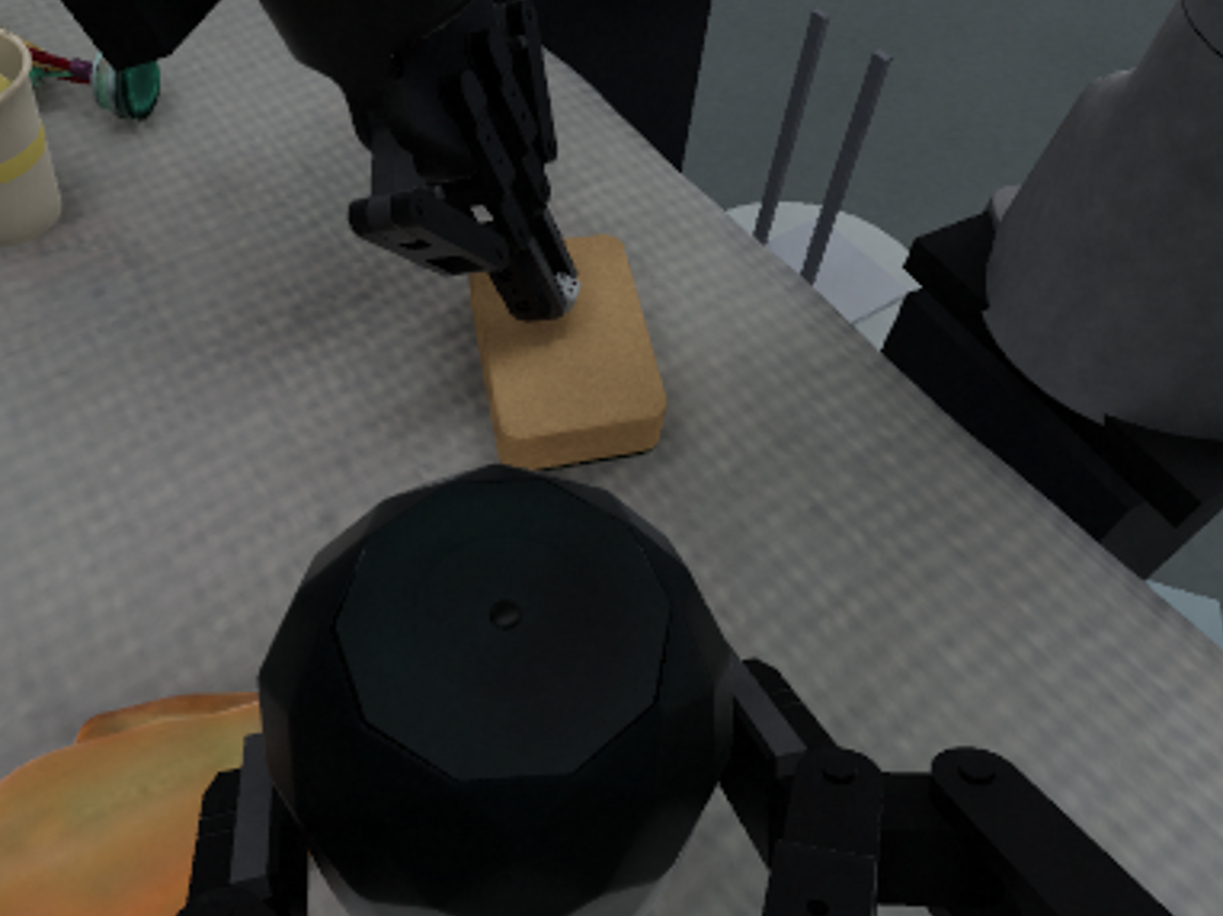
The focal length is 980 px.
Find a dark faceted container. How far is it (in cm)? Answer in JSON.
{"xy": [414, 744], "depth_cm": 12.4}
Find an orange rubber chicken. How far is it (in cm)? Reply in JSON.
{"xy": [120, 863], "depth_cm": 25.8}
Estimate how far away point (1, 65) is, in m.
0.45
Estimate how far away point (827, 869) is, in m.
0.12
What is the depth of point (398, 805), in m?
0.12
